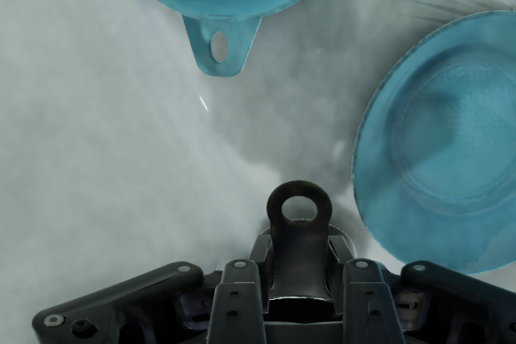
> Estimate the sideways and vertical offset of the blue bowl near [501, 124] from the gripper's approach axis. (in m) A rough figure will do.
right: 0.12 m, up: 0.06 m
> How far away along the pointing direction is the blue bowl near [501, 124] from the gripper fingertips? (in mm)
21 mm
